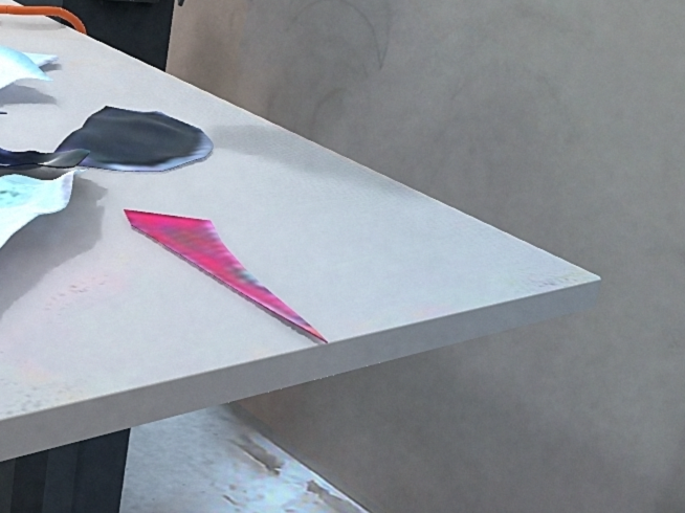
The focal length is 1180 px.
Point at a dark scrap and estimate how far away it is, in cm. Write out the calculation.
Pixel: (137, 135)
Edge pixels: (71, 134), (212, 149)
Size in the image = √((212 − 71)² + (149 − 134)²) = 142 px
True size ≈ 9.5 cm
Depth = focal length × true size / size in the image = 1180 × 9.5 / 142 = 78.9 cm
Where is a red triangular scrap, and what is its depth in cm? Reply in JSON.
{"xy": [195, 249], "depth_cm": 62.5}
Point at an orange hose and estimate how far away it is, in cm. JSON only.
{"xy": [76, 23], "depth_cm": 113.5}
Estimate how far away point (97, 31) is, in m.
1.346
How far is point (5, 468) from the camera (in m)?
1.504
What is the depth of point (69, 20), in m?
1.127
